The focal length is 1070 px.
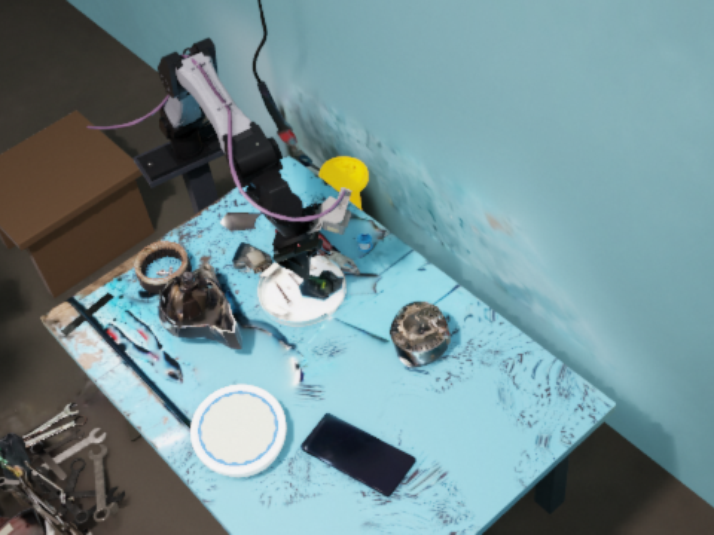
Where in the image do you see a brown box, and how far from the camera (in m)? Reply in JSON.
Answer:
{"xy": [40, 210], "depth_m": 2.432}

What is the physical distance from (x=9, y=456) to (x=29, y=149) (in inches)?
29.54

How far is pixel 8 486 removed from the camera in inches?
85.86

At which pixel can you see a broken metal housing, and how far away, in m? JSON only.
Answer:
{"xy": [183, 305], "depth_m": 1.936}

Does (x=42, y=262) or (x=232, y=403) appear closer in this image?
(x=232, y=403)

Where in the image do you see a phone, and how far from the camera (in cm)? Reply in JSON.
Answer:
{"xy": [380, 455], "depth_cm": 179.0}

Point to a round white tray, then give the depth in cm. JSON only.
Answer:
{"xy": [319, 312], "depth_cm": 200.5}

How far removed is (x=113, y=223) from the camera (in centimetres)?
255.9

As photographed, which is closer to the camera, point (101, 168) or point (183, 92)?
point (183, 92)

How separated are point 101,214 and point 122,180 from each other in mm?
105

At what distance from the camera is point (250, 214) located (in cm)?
218.3

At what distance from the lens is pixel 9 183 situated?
2.498 m

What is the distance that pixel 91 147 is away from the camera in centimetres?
254.9

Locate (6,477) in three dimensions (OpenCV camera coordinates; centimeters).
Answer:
(-72.9, 43.8, 225.0)

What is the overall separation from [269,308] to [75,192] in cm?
71.3

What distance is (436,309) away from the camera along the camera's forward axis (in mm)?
1922

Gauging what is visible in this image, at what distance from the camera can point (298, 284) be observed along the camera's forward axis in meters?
2.046

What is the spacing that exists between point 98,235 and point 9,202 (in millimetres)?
213

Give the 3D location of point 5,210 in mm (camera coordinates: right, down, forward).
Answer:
(-795, -129, 2443)

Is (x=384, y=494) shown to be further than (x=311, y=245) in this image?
No

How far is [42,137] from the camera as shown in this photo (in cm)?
258.9
